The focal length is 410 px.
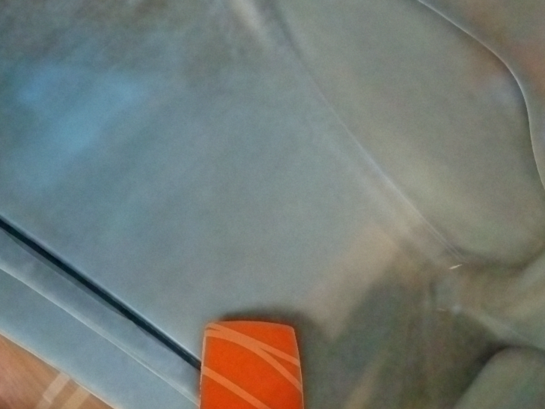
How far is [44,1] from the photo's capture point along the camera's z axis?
0.210ft

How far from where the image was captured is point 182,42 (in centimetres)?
9.3

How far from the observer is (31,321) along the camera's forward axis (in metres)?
0.111

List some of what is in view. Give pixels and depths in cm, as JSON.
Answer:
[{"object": "orange salmon sushi toy", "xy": [266, 362], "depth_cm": 10.4}]

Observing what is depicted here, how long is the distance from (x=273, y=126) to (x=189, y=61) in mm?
33

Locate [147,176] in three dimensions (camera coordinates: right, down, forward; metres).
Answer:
(-0.033, -0.008, 0.103)

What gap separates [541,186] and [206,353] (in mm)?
95

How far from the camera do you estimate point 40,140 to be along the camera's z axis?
0.265ft

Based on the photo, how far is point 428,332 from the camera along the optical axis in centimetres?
13.0

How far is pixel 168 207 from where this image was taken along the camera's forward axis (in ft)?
0.357

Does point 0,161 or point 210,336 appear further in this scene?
point 210,336

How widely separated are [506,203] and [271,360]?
0.246ft

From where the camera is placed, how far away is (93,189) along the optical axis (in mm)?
95

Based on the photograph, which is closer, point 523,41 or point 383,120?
point 523,41

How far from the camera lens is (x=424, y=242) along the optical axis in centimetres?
13.4

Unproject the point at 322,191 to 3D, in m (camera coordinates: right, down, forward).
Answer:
(0.016, -0.004, 0.129)

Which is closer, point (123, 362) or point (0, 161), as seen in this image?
point (0, 161)

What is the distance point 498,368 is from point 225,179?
10.7 cm
